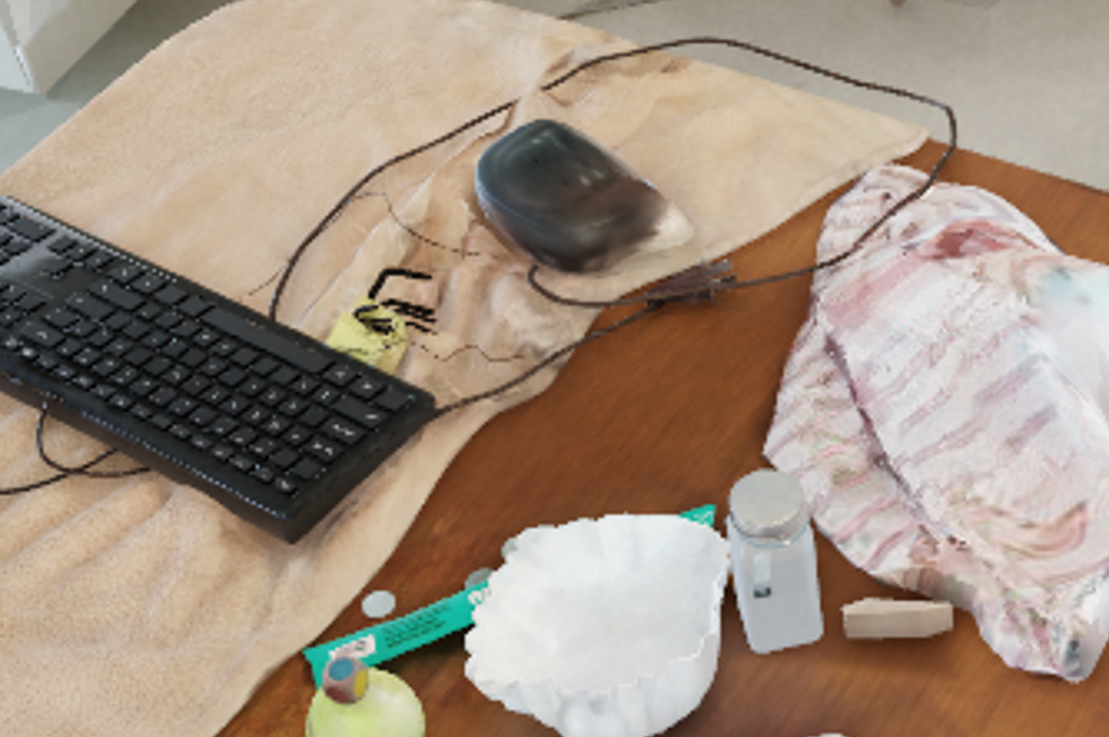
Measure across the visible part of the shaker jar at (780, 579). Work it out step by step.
Real span ≈ 4.6 cm
Edges: (734, 585), (816, 575)
Apparent span = sqrt((816 - 734)^2 + (585 - 575)^2) = 83 px
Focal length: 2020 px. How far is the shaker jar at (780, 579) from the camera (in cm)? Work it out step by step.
Depth = focal length * real span / apparent span = 2020 * 4.6 / 83 = 112.0 cm
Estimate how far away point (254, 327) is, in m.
1.337
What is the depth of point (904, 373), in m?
1.250
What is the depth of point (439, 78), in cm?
154.1
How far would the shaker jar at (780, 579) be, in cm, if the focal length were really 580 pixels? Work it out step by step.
Depth = focal length * real span / apparent span = 580 * 4.6 / 83 = 32.1 cm
